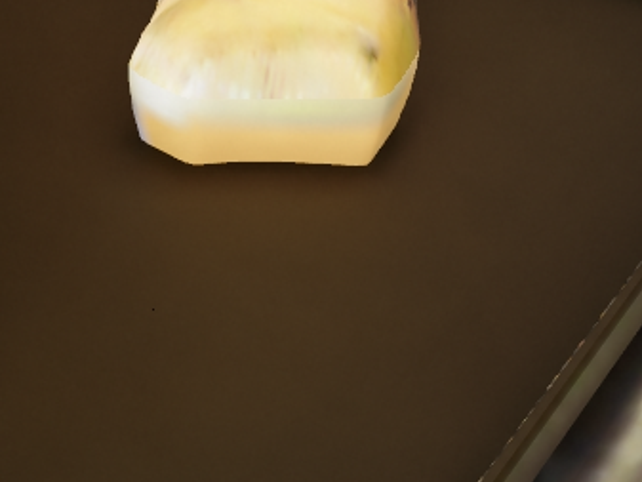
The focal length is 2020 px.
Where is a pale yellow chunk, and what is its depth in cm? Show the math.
Pixel: (279, 16)
Endpoints: (137, 47), (418, 50)
Size in the image = sqrt((418 - 137)^2 + (50 - 47)^2) = 281 px
Real size ≈ 4.0 cm
Depth = focal length * real size / size in the image = 2020 * 4.0 / 281 = 28.8 cm
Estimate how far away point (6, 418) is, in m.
0.233
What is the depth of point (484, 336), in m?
0.254
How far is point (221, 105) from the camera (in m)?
0.279
